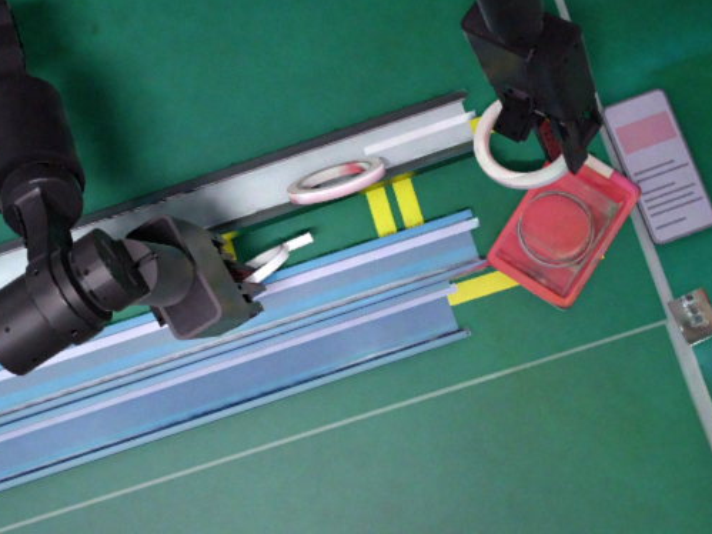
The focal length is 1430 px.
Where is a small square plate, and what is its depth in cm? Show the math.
Pixel: (689, 310)
Edges: (684, 295), (706, 338)
Size in the image = √((706 − 684)² + (338 − 295)²) = 48 px
True size ≈ 4.8 cm
Depth = focal length × true size / size in the image = 1430 × 4.8 / 48 = 143.0 cm
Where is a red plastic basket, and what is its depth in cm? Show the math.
Pixel: (607, 189)
Edges: (525, 286), (603, 162)
Size in the image = √((603 − 525)² + (286 − 162)²) = 146 px
True size ≈ 15.1 cm
Depth = focal length × true size / size in the image = 1430 × 15.1 / 146 = 147.9 cm
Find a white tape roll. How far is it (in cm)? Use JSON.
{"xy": [490, 113], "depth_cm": 139.0}
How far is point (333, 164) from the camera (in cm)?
150.9
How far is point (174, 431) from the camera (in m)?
1.429
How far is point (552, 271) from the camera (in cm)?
148.5
